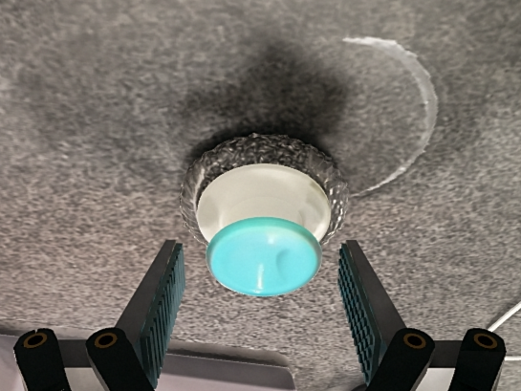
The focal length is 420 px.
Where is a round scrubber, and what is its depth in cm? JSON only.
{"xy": [248, 220], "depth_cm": 18.1}
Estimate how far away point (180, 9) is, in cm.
17.0
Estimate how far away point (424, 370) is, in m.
0.11
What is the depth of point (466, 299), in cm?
29.3
